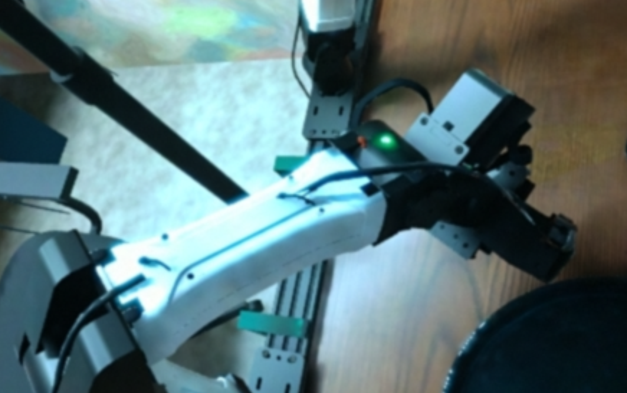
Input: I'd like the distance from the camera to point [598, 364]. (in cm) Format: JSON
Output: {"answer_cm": 59.8}
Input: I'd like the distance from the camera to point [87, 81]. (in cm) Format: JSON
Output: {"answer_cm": 37.4}
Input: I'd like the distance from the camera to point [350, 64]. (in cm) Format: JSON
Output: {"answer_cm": 78.8}
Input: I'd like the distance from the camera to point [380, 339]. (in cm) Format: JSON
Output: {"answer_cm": 68.9}
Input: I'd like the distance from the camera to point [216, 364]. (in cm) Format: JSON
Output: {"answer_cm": 156.0}
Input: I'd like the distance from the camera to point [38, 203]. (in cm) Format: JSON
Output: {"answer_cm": 206.0}
